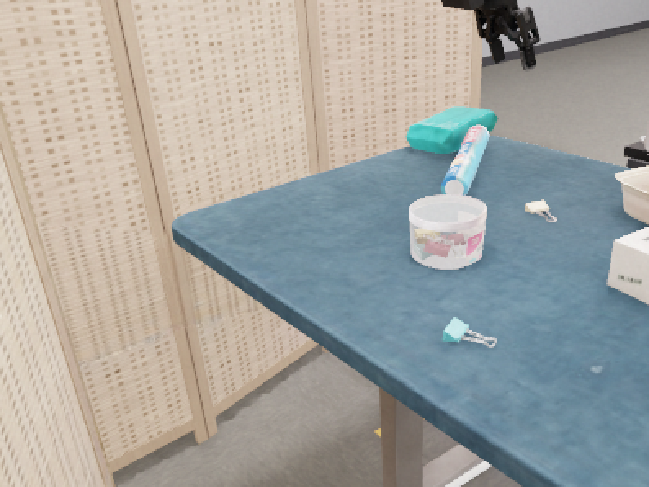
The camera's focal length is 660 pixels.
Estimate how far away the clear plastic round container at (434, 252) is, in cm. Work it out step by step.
True size ≈ 9.3 cm
Opposite edges: (410, 246), (482, 244)
Size in the image = sqrt((482 - 410)^2 + (246 - 244)^2) = 72 px
Distance from the camera = focal length * true size / size in the image = 660 * 9.3 / 72 = 85.3 cm
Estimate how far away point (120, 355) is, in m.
1.455
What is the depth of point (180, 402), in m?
1.610
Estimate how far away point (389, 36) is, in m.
1.677
